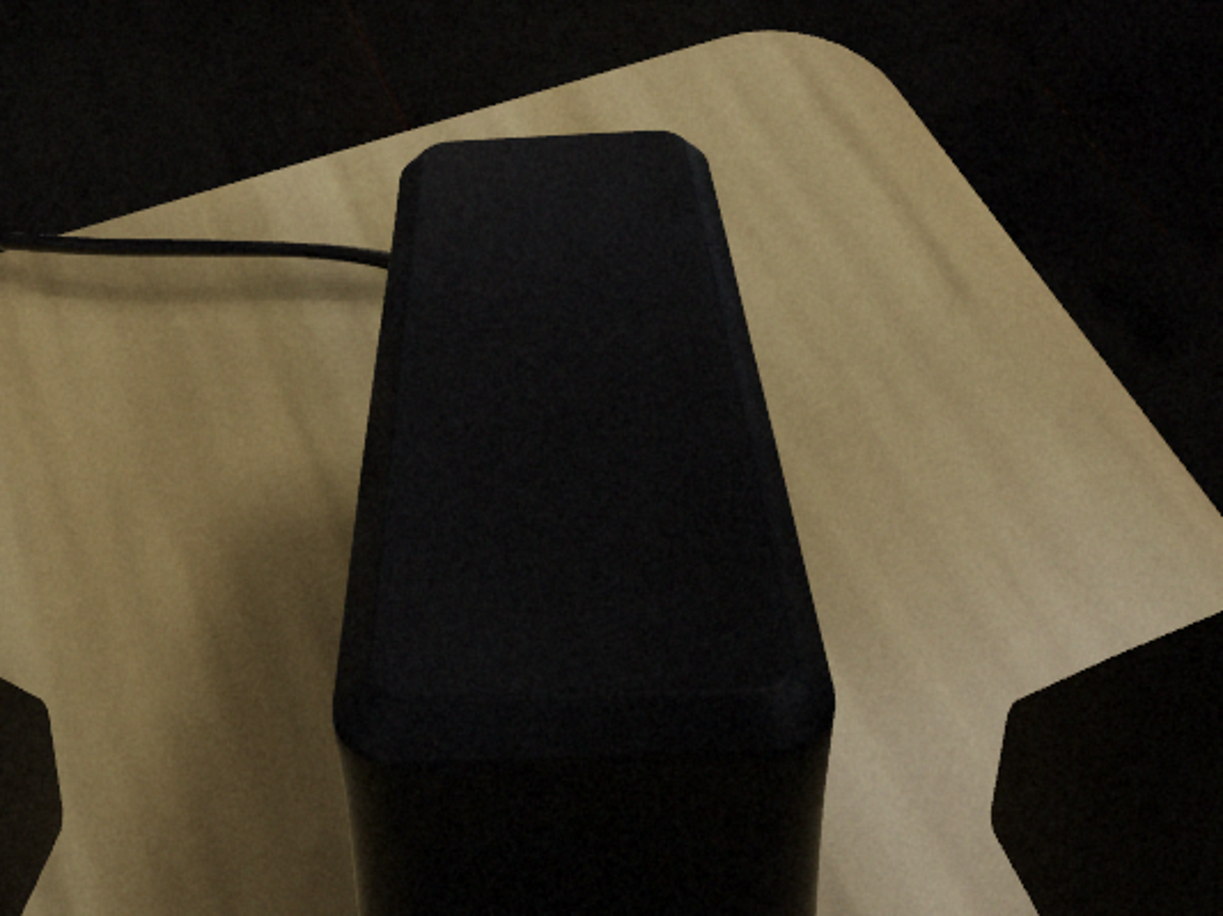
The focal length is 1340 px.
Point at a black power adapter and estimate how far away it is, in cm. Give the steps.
Position in the image: (512, 595)
Edge pixels: (353, 523), (793, 523)
Size in pixels = 793 − 353 = 440 px
Physical size ≈ 2.9 cm
Depth = focal length × physical size ÷ size in pixels = 1340 × 2.9 ÷ 440 = 8.8 cm
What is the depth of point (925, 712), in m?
0.159
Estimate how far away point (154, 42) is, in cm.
140.0
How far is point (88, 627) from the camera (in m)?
0.166
